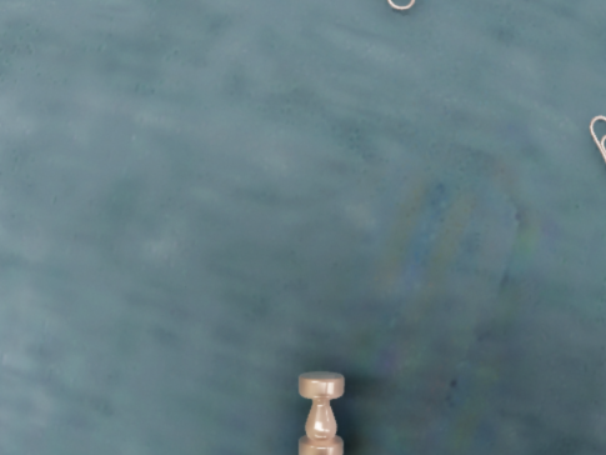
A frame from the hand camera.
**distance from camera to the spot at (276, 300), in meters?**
0.157 meters

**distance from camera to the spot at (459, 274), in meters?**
0.155 meters

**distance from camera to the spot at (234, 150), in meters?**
0.159 meters

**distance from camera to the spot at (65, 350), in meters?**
0.158 meters

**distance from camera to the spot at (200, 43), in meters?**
0.161 meters

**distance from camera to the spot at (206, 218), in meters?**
0.159 meters

